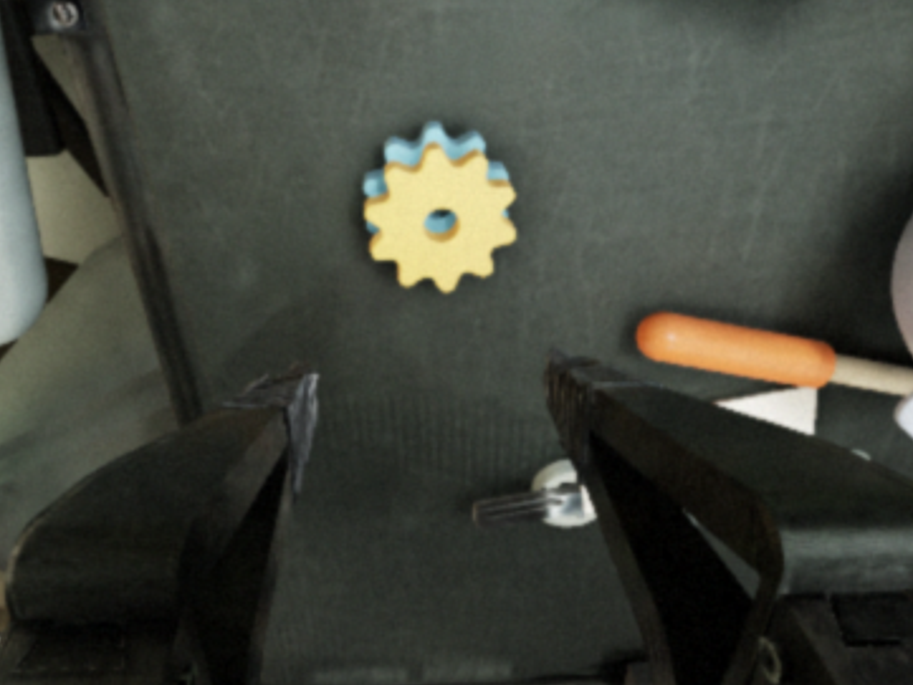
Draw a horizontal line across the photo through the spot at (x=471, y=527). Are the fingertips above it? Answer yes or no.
yes
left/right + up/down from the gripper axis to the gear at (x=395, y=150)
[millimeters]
left 6 millimeters and up 20 millimeters
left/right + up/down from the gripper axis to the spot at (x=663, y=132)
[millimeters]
right 89 millimeters and up 23 millimeters
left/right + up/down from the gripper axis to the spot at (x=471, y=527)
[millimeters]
right 36 millimeters and down 179 millimeters
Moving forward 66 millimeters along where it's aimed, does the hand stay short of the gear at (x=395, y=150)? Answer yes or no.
yes
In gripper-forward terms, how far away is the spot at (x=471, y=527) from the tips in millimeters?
110 millimeters
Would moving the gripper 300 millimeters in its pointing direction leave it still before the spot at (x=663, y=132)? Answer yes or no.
no
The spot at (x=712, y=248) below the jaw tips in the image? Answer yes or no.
no
